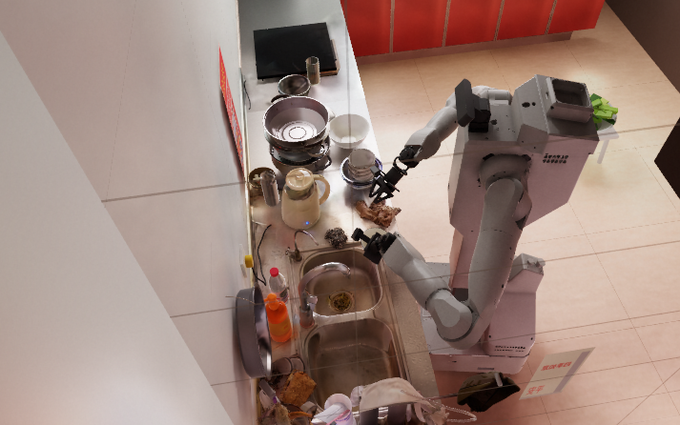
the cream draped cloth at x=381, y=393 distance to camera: 1.54m
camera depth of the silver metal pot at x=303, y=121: 2.37m
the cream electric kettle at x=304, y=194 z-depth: 2.19m
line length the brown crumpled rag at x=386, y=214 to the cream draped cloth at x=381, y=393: 0.91m
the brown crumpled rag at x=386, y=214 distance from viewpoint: 2.30m
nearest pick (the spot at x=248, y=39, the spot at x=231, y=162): the spot at x=231, y=162
